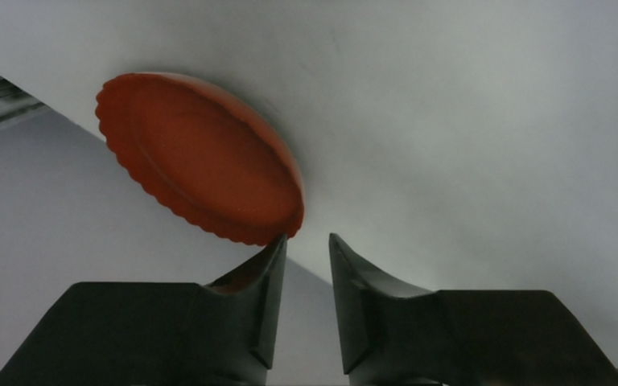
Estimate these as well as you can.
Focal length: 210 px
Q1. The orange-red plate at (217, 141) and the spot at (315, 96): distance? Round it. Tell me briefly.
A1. About 9 centimeters apart.

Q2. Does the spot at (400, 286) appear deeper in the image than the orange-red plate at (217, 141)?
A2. no

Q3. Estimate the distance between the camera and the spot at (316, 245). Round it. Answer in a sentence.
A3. It's 24 centimeters away.

